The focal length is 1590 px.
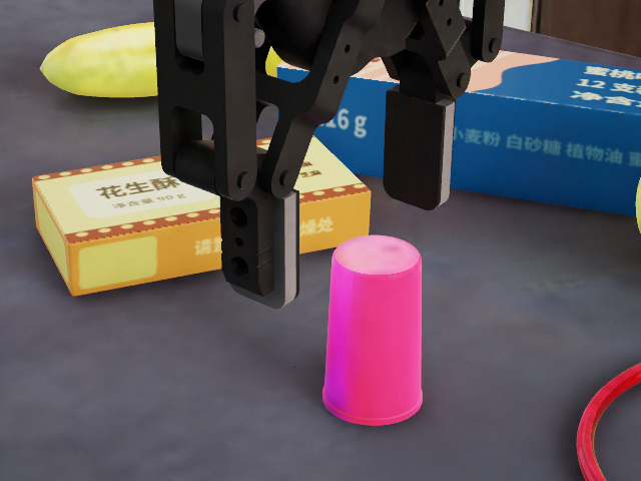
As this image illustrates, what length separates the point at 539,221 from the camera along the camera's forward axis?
647mm

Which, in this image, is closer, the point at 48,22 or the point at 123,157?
the point at 123,157

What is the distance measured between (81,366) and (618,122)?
0.24m

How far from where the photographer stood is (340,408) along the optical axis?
20.34 inches

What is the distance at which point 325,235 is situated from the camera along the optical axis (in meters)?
0.62

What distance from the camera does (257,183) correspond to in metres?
0.44

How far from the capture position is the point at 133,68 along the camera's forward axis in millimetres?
739

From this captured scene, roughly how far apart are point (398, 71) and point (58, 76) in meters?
0.28

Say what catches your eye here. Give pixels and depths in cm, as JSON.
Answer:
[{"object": "yellow banana", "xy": [110, 72], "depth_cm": 73.7}, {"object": "pink cup", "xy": [389, 349], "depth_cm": 50.3}, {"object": "red ring", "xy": [590, 475], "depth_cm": 48.3}]

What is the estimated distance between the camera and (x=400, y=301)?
1.631ft

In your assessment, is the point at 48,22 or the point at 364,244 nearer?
the point at 364,244

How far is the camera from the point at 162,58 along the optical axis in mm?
417

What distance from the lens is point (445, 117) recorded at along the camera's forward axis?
504 millimetres

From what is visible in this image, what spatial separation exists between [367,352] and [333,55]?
11.1cm

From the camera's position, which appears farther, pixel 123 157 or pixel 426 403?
pixel 123 157

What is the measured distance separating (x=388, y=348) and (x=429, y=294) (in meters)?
0.09

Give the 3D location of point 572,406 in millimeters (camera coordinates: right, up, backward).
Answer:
(83, -55, -526)

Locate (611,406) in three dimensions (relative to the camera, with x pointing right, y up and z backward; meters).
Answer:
(0.096, -0.055, -0.526)
